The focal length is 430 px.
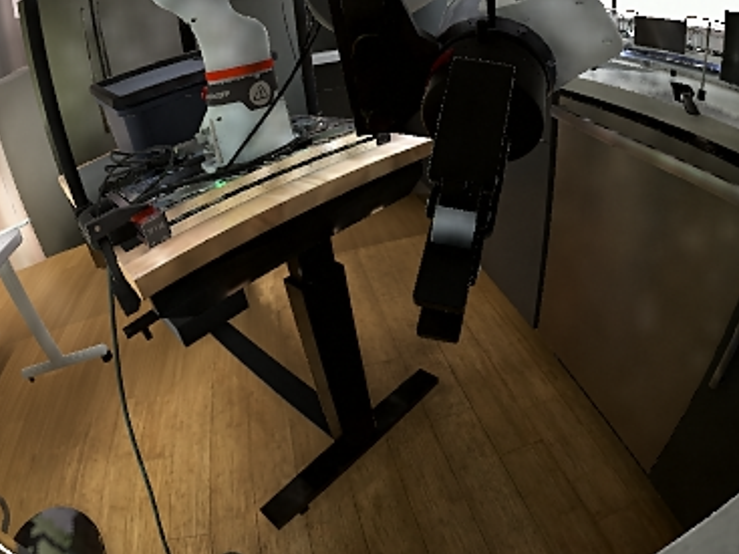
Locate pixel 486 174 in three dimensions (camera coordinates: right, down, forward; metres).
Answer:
(0.044, -0.040, 0.158)

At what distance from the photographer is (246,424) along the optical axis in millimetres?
1286

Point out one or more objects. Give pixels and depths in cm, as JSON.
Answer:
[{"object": "dishwasher door", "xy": [607, 311], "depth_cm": 89.8}]

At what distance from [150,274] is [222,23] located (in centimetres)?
38.3

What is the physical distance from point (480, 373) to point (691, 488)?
0.773 m

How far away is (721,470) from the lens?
0.549m

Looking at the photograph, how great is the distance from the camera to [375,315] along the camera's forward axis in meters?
1.668

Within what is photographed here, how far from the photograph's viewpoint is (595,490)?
0.905 m

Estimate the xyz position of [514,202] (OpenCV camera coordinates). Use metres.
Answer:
(0.440, -0.233, 1.249)

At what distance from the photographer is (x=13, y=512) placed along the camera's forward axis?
3.280 feet

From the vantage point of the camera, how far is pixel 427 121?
0.245 meters

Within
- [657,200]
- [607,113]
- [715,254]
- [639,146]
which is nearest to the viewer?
[715,254]

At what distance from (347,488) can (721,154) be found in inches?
44.94

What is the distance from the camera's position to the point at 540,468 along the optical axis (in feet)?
3.285

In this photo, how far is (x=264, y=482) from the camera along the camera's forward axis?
3.593 feet

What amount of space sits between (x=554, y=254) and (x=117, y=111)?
1.090m

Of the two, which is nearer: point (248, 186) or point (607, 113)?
point (248, 186)

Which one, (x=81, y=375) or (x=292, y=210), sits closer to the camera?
(x=292, y=210)
